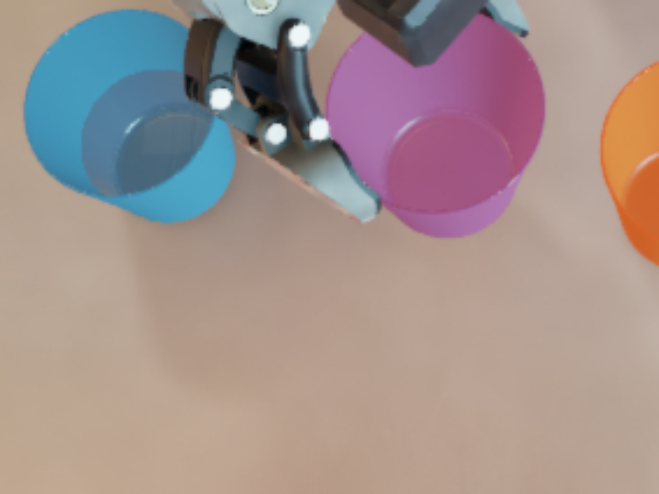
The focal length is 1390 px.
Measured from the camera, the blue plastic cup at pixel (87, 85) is 0.589 m away.
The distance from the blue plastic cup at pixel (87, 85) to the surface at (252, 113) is 0.144 m.
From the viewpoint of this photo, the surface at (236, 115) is 0.468 m away.
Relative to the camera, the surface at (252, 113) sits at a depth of 0.470 m.
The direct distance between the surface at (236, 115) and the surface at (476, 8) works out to 0.119 m.
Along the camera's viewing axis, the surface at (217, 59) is 0.452 m out.
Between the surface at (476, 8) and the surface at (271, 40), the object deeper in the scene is the surface at (271, 40).
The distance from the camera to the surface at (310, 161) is 0.463 m.
